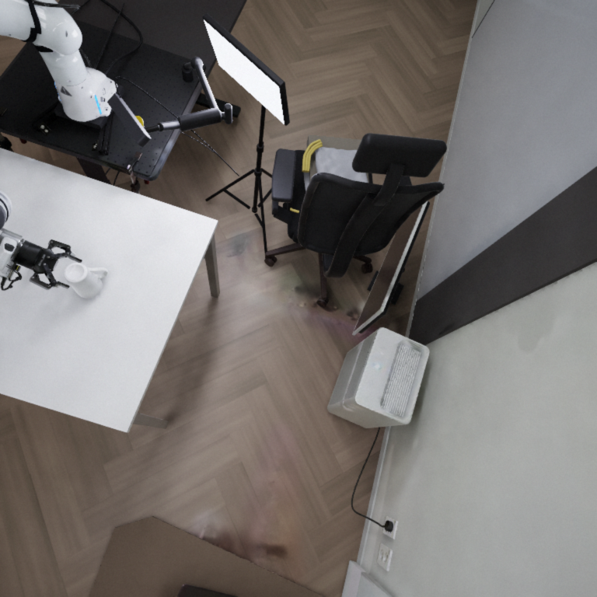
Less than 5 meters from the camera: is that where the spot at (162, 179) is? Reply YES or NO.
YES
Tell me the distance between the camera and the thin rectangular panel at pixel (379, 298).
Roughly 1.83 meters from the viewpoint.
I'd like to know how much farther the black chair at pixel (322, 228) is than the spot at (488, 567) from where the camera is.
0.59 meters more distance.
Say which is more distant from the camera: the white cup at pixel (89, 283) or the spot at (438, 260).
The spot at (438, 260) is the more distant one.
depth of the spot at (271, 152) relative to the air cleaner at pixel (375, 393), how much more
Depth difference is 0.95 meters.
